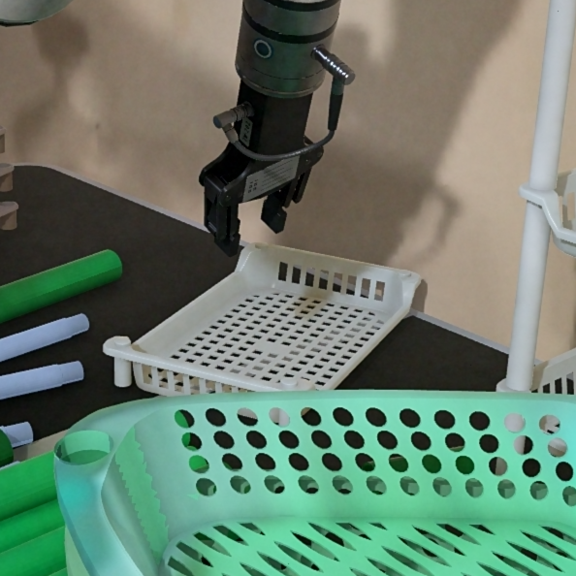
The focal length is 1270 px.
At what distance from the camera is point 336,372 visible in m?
1.00

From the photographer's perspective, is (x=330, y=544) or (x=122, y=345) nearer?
(x=330, y=544)

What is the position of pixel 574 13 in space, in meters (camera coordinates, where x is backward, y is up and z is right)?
(-0.761, 0.164, 0.171)

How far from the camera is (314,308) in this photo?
3.837 feet

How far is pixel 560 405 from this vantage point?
2.149 feet

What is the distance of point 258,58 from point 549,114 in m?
0.18

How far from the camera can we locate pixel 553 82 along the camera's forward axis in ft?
2.54

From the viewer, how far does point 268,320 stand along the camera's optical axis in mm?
1141

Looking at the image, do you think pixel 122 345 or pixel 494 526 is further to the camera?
pixel 122 345

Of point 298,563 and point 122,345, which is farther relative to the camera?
point 122,345

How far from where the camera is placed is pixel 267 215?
35.69 inches

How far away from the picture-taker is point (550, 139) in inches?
31.04

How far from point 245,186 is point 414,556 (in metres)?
0.29

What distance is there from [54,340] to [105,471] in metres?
0.48

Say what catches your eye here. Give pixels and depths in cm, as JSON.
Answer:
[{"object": "white basket", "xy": [236, 292], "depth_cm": 118.5}, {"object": "white rod", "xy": [34, 335], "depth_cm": 105.9}]

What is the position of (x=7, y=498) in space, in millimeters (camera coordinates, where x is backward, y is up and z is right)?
(-769, -128, -170)

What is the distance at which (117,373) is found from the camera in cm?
99.7

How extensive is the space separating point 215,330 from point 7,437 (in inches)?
11.15
